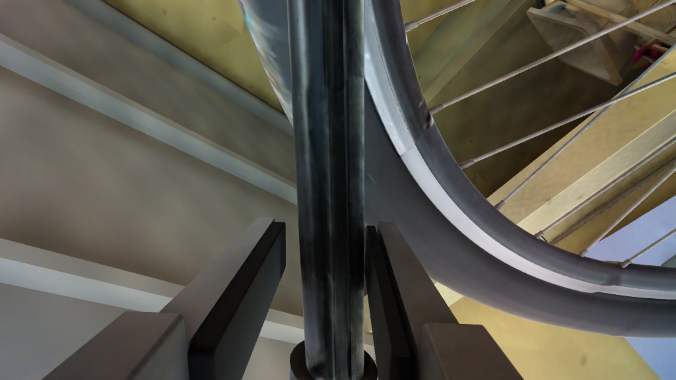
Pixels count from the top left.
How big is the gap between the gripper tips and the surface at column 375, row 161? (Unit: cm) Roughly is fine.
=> 10 cm away.
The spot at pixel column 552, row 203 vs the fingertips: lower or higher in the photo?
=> In the photo, the spot at pixel column 552, row 203 appears higher than the fingertips.
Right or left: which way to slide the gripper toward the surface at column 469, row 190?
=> Right, no doubt.
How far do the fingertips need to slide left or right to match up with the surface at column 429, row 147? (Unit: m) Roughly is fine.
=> From here, 0.05 m right.
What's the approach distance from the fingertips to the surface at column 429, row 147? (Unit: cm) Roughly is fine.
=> Around 11 cm to go.
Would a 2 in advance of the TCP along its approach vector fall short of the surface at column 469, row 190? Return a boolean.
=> true
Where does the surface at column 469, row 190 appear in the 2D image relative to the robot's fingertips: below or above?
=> The surface at column 469, row 190 appears above the robot's fingertips in the 2D image.
